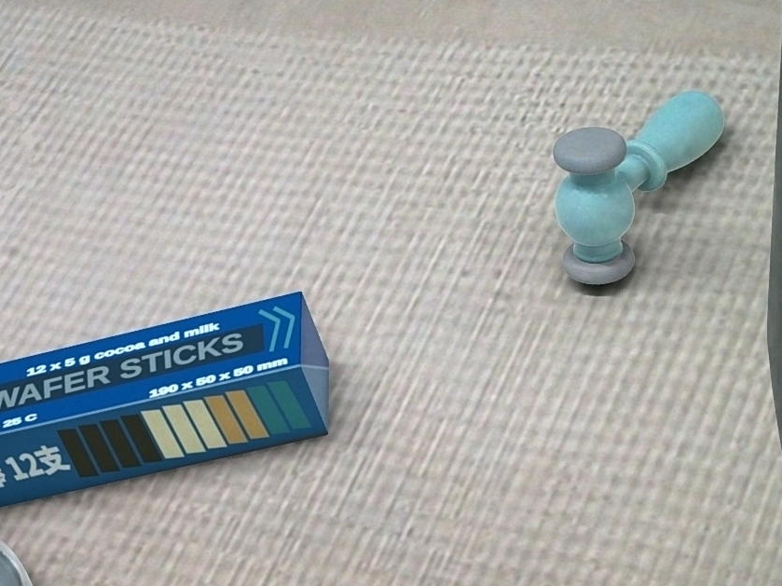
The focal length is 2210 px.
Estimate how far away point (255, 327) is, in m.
1.05
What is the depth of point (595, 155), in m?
1.03
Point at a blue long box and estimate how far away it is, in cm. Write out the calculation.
Position in the image: (97, 398)
Edges: (93, 341), (126, 479)
Span in the image = √((126 − 93)² + (479 − 341)²) = 142 px
True span ≈ 6.9 cm
Distance = focal length × true span / span in the image = 2210 × 6.9 / 142 = 107.4 cm
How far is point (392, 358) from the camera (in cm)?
108.0
